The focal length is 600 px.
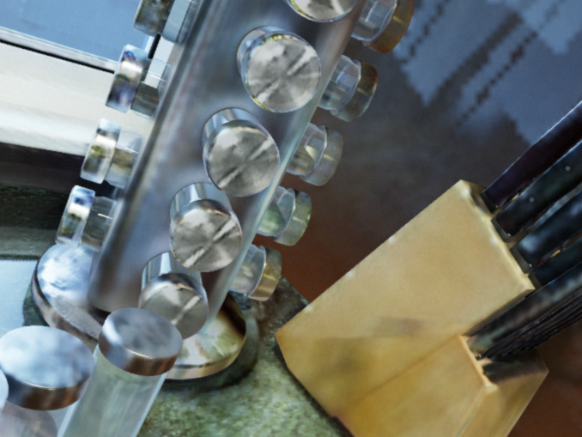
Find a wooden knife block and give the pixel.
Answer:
[374, 347]

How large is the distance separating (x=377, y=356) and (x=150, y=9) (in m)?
0.297

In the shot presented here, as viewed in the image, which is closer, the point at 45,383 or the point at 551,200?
the point at 45,383

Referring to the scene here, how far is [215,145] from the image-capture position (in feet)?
1.173

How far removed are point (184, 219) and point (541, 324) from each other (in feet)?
0.802

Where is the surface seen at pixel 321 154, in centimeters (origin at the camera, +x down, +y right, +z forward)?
(-4.9, 2.4, 46.1)

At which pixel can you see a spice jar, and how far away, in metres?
(147, 82), 0.410 metres

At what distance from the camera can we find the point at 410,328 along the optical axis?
439 mm

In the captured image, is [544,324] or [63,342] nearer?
[63,342]

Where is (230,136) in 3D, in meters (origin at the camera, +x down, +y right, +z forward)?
(-0.049, -0.036, 0.357)

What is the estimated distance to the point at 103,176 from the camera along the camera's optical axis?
1.413ft

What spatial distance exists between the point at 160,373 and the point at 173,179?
14.3cm

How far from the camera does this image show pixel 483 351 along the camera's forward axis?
0.407m

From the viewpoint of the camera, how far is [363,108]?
17.70 inches

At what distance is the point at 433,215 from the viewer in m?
0.432

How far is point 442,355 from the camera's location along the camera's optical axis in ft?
1.378

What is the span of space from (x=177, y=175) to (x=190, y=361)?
0.456 feet

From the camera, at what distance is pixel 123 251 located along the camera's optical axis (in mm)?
427

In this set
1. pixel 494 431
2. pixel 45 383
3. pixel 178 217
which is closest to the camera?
pixel 45 383
